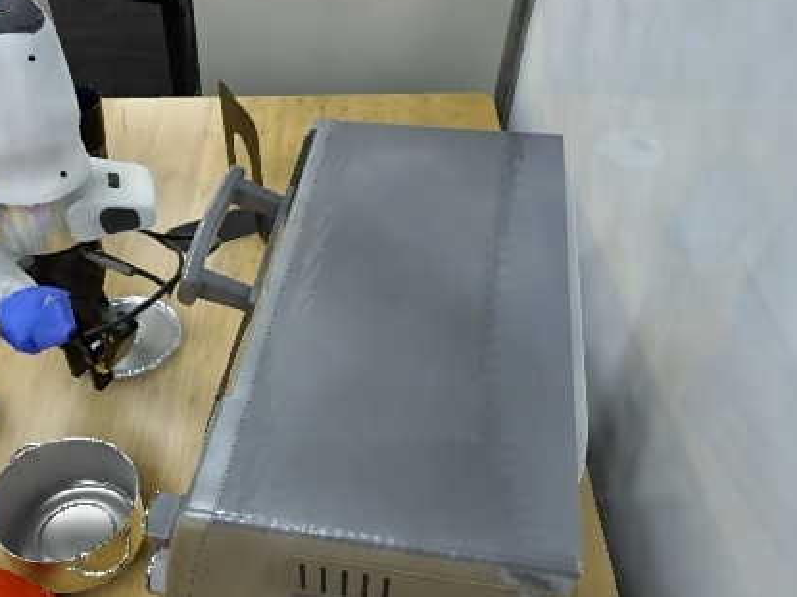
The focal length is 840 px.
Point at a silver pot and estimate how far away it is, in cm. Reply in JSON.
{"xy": [79, 521], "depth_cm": 71.3}
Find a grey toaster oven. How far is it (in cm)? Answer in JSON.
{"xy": [371, 363], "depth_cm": 48.2}
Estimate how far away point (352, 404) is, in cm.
46.2
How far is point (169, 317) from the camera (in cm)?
88.4
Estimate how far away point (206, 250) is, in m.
0.546
